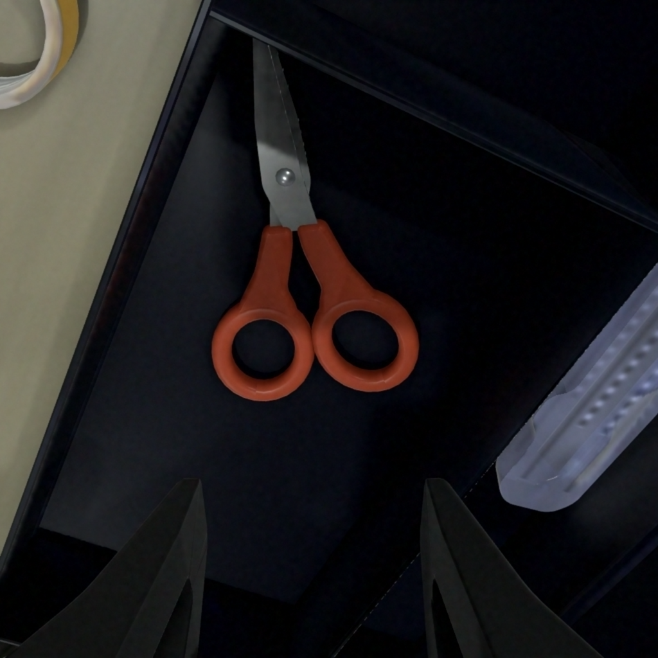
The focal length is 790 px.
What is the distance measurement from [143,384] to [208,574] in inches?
3.00

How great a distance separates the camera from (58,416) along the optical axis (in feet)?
0.546

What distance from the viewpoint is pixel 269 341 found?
0.197 metres

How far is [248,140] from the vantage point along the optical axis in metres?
0.167

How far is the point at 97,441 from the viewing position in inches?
8.53

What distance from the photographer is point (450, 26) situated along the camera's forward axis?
15.4 centimetres

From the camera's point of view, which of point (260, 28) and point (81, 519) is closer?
point (260, 28)

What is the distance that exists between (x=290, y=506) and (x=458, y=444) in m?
0.063

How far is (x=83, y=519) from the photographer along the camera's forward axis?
234 mm

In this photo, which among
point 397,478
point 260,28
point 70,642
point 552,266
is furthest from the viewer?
point 397,478

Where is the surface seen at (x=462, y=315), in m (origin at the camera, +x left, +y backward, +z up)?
(-0.032, -0.192, 0.003)

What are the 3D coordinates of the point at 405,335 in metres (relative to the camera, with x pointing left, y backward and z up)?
(-0.018, -0.188, -0.001)

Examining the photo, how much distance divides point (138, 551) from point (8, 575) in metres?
0.141

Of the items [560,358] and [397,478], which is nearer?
[560,358]

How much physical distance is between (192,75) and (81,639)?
9.1 cm

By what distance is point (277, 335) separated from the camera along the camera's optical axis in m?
0.196

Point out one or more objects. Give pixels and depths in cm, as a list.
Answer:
- orange scissors (282,136): 16.2 cm

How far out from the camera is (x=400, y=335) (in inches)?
7.39
